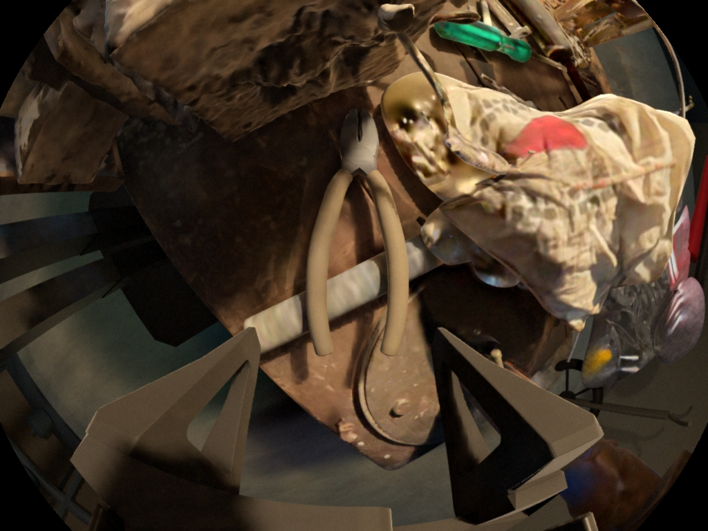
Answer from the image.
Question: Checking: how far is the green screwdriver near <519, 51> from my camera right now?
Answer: 16.4 centimetres

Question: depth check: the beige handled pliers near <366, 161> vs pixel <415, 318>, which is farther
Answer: Pixel <415, 318>

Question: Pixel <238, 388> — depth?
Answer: 9.2 centimetres

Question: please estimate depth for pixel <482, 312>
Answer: 22.4 centimetres

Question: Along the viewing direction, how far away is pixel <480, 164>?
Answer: 12.5 centimetres

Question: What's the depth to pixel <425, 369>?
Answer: 22.4 centimetres

